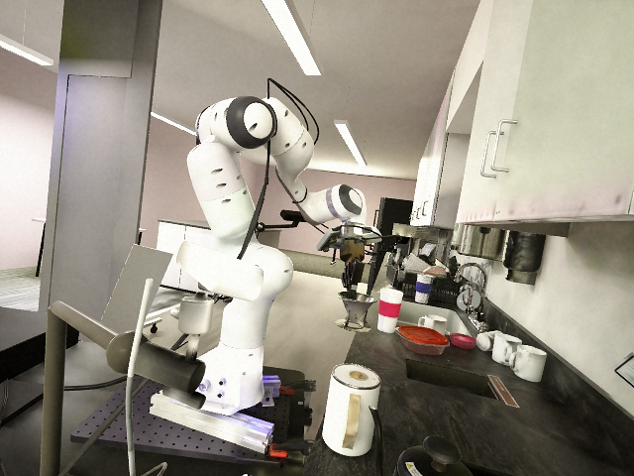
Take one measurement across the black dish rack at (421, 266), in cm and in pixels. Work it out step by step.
Physical size: about 51.3 cm
Edge pixels: (389, 263), (465, 278)
Apparent size = sqrt((465 - 389)^2 + (278 - 263)^2) = 77 px
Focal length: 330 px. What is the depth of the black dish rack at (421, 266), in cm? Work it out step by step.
Distance from the camera = focal length * physical size / apparent size = 330 * 51.3 / 77 = 219.9 cm
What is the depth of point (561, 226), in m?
1.074
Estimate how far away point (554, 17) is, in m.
0.557
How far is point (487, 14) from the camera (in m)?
1.206
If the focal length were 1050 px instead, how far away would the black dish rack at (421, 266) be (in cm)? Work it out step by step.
Distance from the camera = focal length * physical size / apparent size = 1050 * 51.3 / 77 = 699.5 cm
